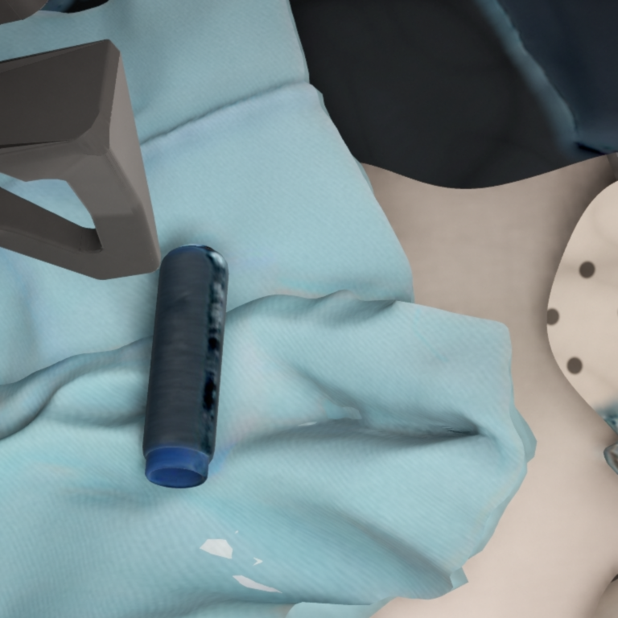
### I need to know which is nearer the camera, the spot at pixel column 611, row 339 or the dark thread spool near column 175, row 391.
The dark thread spool near column 175, row 391.

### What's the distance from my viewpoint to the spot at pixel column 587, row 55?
About 56 cm.

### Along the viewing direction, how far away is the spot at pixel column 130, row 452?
About 48 cm.

